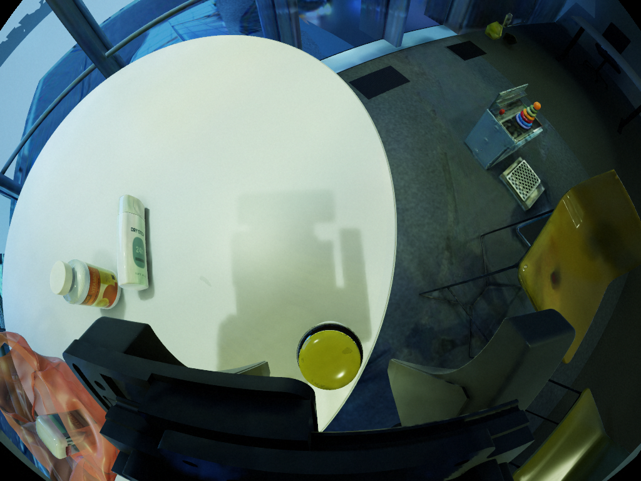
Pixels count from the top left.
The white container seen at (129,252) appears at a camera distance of 25.7cm.
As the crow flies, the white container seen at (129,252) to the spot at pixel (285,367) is 22.4cm.
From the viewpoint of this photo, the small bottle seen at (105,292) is 25.0cm away.
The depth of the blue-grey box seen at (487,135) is 130.4cm.
